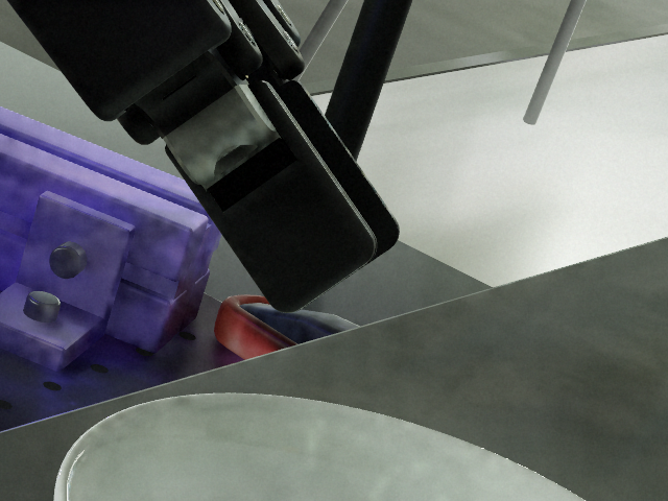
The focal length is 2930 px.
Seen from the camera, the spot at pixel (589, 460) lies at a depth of 27.4 inches.
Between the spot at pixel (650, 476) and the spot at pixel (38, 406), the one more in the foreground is the spot at pixel (650, 476).
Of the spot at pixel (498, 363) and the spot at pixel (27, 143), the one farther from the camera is the spot at pixel (27, 143).
